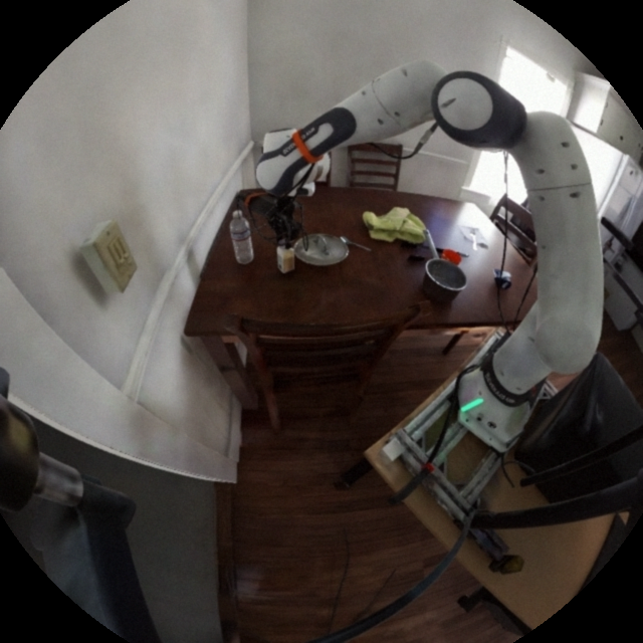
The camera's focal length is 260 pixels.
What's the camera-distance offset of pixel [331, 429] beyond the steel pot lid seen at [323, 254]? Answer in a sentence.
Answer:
My estimate is 40.7 cm.
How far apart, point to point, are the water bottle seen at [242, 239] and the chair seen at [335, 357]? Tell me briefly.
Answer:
Approximately 47.4 cm.
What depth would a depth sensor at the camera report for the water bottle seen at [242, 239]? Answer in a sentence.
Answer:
It's about 78.3 cm away.
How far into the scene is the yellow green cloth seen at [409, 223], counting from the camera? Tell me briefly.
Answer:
Depth: 101.1 cm.
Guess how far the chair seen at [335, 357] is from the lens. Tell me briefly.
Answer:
Around 72.8 cm.
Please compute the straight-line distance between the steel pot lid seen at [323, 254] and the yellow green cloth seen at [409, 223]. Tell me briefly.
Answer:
Approximately 44.9 cm.
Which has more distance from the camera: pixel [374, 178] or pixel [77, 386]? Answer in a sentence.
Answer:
Pixel [374, 178] is the more distant one.
